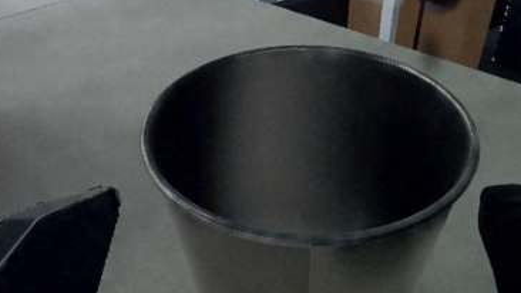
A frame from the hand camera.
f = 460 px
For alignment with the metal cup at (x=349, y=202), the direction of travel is right.
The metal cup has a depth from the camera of five inches.
